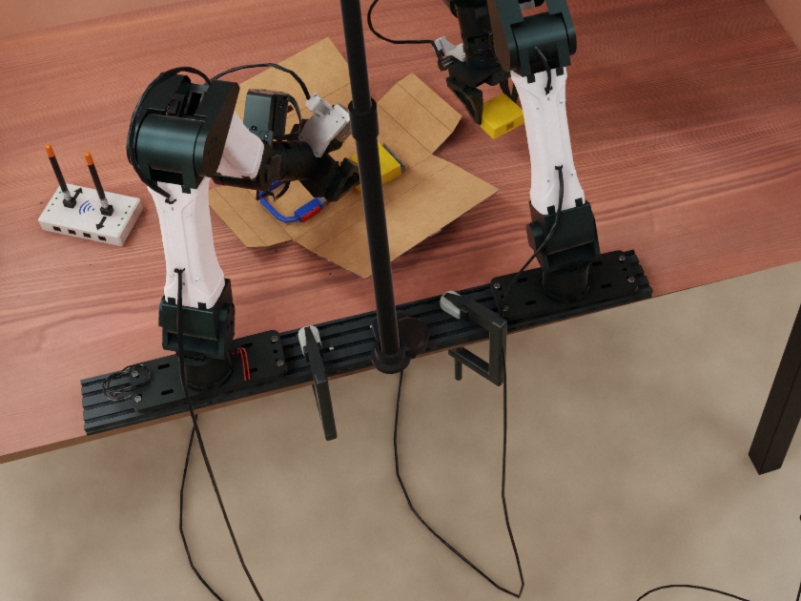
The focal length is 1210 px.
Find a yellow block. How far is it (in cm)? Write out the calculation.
Pixel: (503, 111)
Edges: (479, 126), (517, 105)
Size in pixels = √((517 - 479)² + (126 - 105)²) = 43 px
True size ≈ 6.7 cm
Depth = focal length · true size / size in pixels = 1210 · 6.7 / 43 = 188.5 cm
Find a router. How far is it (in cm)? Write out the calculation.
Pixel: (76, 217)
Edges: (57, 189), (142, 207)
Size in pixels = √((142 - 57)² + (207 - 189)²) = 87 px
True size ≈ 13.3 cm
Depth = focal length · true size / size in pixels = 1210 · 13.3 / 87 = 185.0 cm
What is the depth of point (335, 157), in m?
1.89
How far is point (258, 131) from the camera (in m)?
1.65
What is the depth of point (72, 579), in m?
2.24
